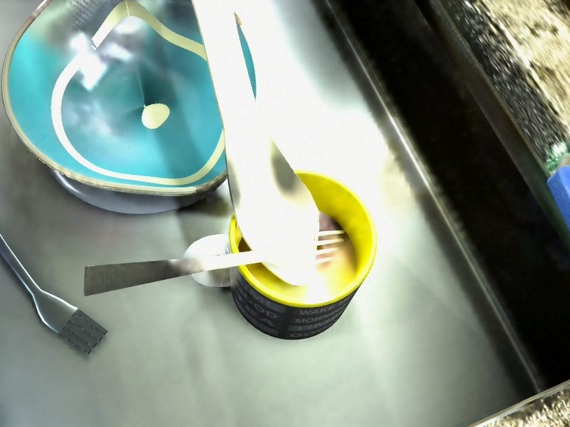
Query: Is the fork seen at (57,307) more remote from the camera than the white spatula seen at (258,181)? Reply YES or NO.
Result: YES
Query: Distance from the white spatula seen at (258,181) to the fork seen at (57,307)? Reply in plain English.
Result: Estimated: 16.9 cm.
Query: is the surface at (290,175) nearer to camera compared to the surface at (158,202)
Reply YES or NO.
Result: YES
